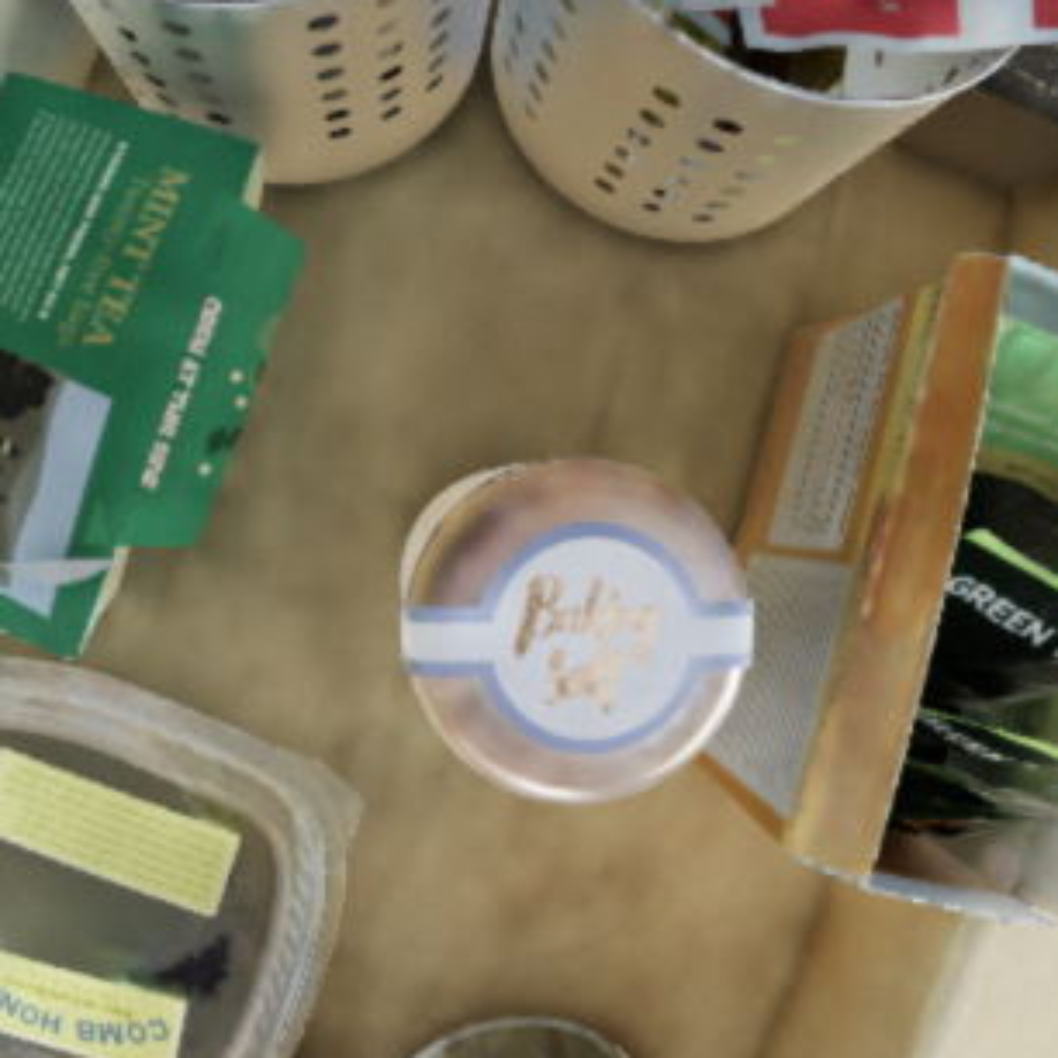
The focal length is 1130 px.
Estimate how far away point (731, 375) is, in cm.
33.6
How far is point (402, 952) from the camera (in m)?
0.345
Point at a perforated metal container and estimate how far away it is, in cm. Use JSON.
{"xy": [586, 32], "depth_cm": 22.7}
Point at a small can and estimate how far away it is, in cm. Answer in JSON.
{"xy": [565, 658], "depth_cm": 19.9}
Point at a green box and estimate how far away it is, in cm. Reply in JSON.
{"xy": [88, 447], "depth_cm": 24.9}
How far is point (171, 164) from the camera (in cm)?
25.0
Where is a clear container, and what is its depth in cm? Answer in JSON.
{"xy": [91, 938], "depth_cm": 28.0}
